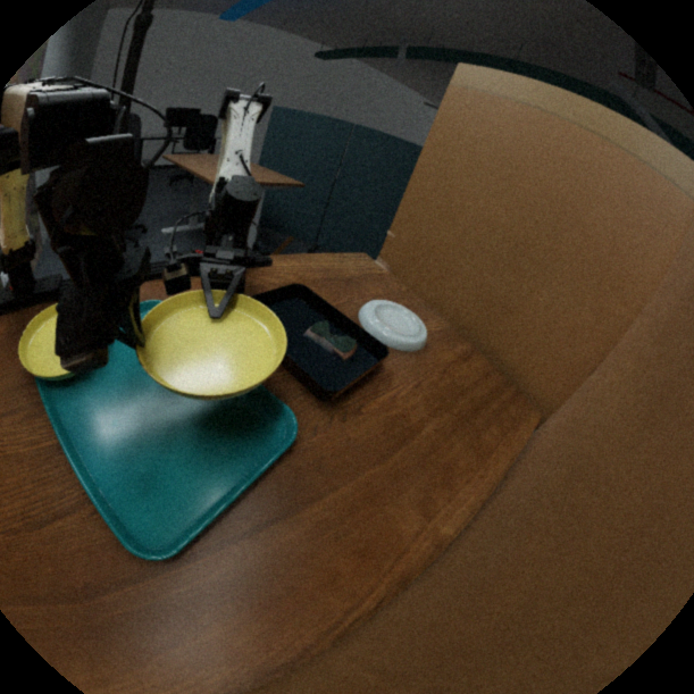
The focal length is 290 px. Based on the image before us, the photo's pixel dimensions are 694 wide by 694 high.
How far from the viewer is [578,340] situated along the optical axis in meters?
0.557

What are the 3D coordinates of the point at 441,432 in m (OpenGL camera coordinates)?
(0.173, -0.156, -0.507)

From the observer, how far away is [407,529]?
34.8cm

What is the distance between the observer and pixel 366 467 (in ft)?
1.342

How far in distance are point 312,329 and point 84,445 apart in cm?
44.3

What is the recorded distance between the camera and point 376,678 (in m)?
0.108

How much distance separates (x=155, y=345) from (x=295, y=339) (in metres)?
0.286

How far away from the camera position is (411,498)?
389mm

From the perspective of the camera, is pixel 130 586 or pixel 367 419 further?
pixel 367 419

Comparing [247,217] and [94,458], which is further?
[247,217]

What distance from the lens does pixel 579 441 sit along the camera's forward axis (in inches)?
10.56

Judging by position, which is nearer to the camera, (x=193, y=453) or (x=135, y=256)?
(x=135, y=256)

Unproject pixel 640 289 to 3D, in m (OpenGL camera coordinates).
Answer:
(0.647, 0.130, -0.412)

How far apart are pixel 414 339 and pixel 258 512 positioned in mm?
495

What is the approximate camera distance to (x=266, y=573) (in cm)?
25.6

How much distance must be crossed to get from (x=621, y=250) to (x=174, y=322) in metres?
0.860

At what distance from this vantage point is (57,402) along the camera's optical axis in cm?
28.3

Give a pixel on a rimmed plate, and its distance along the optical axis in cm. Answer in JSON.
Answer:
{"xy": [410, 337], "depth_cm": 66.6}
